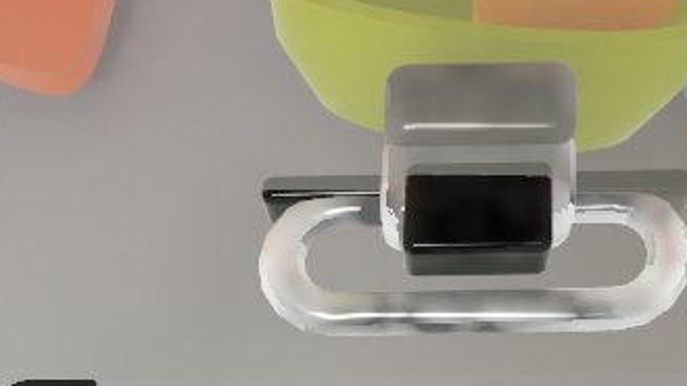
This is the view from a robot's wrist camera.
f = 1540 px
Say the depth of the surface at 652,213. Answer in cm. Tell me briefly.
Maybe 13.0cm.
What depth does the camera see the surface at 552,186 at? Answer in cm. Tell me briefly.
12.8cm.
From the camera, how far is the surface at 280,253? Answer in cm. Tell me briefly.
Around 13.0cm.
what depth is the surface at 278,301 at
Answer in cm. Tell me briefly.
About 12.9cm from the camera.
Need depth of the surface at 416,228 from the camera. Answer in cm. Tell me briefly.
Roughly 12.7cm from the viewpoint.
Would you say the surface at 523,311 lies more than 20cm from where the camera is? (Y/N)
N
What's the z-distance of the surface at 381,309 from the camera? Answer in cm. Tell me briefly.
Looks like 12.8cm.
